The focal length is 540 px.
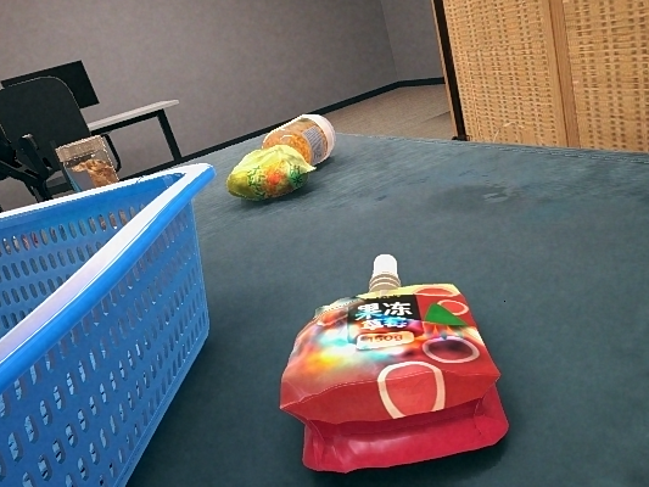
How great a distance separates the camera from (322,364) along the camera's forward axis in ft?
0.74

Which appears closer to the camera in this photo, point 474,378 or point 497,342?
point 474,378

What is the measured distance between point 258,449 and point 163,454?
0.166 feet

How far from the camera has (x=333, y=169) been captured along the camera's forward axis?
68.9 cm

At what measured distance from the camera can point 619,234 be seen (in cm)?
33.0

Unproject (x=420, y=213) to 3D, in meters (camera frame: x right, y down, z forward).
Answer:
(0.083, -0.026, 0.458)

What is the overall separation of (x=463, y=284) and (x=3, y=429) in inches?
9.70

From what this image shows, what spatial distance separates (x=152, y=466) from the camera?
0.25 m

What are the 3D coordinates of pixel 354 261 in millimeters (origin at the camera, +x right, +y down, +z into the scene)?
(23, 13, 405)

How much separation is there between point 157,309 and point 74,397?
7.2 cm

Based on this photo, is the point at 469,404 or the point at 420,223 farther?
the point at 420,223

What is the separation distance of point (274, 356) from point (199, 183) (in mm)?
107

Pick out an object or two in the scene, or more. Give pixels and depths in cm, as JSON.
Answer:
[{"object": "blue basket", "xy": [162, 234], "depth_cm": 28.3}, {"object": "yellow pouch", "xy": [252, 180], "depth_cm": 61.4}]

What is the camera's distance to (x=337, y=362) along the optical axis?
0.732 feet

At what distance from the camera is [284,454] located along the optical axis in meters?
0.23

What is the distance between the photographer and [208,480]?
23.4cm

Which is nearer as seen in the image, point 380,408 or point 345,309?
point 380,408

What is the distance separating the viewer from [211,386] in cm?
30.2
